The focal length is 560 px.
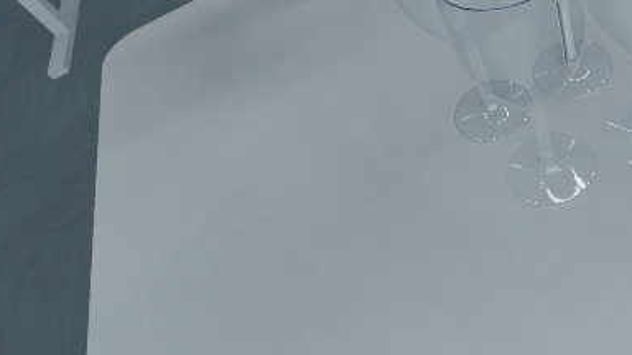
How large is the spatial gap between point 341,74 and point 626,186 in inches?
11.58

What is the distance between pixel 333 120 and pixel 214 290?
17.5cm

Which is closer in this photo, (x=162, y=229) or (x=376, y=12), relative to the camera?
(x=162, y=229)

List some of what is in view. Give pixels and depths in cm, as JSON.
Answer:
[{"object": "clear wine glass", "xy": [519, 27], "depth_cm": 24.5}]

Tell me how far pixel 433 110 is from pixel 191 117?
10.61 inches

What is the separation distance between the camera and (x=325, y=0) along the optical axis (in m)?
0.642

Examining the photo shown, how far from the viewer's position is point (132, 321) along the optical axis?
0.505 metres

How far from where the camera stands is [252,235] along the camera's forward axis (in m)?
0.497

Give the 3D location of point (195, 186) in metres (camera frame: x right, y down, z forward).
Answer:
(-0.108, 0.006, 0.562)

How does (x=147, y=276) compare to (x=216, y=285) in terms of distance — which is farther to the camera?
(x=147, y=276)

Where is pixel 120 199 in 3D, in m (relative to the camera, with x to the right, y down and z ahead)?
(-0.182, 0.018, 0.598)

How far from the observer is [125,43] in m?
0.771

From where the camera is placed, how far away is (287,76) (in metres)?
0.595

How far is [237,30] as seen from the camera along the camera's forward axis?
0.682 metres

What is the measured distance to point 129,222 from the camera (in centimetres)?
57.3

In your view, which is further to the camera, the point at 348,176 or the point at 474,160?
the point at 348,176

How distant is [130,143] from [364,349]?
367 millimetres

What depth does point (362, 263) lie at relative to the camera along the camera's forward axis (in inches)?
17.02
